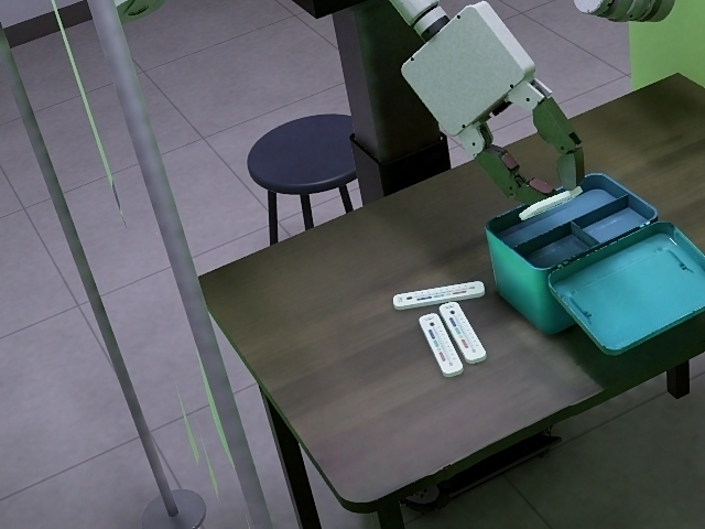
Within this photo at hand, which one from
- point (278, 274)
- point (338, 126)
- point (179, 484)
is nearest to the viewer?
point (278, 274)

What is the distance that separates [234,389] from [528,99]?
60.05 inches

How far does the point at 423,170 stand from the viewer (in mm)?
2322

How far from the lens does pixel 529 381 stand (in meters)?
1.822

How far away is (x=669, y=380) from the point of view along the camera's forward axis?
278.0 cm

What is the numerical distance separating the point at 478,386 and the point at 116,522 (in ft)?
4.040

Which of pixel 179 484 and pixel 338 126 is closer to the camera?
pixel 179 484

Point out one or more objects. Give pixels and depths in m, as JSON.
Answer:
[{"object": "white thermometer", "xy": [537, 209], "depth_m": 1.673}, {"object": "teal box", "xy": [644, 291], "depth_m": 1.804}]

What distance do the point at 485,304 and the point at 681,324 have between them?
298mm

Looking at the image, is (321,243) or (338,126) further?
(338,126)

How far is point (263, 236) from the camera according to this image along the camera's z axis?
356.7 centimetres

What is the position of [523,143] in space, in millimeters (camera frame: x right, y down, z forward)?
(313, -220, 2331)

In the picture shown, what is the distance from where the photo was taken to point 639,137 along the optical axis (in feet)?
7.493

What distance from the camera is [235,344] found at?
6.577 ft

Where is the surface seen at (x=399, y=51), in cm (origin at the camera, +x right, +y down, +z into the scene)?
(8.0, -36.5, 218.7)

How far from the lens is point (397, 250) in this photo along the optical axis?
2132 millimetres

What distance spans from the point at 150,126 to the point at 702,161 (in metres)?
1.292

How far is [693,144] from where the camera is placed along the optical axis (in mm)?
2235
